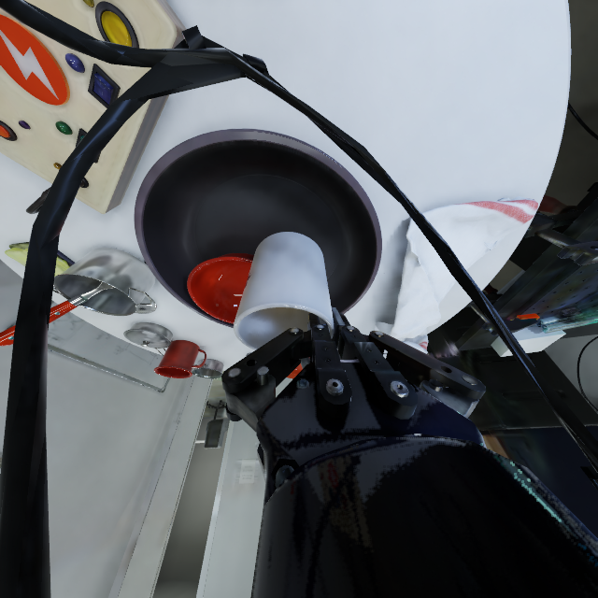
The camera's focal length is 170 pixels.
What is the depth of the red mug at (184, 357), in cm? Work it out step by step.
True size ≈ 11.4 cm
Opposite edges: (172, 377), (194, 343)
Size in pixels = √((194 − 172)² + (377 − 343)²) = 40 px
Distance from the camera = focal length × true size / size in pixels = 170 × 11.4 / 40 = 48.5 cm
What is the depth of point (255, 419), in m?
0.073
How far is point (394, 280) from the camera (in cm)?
34.6
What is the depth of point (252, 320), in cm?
17.2
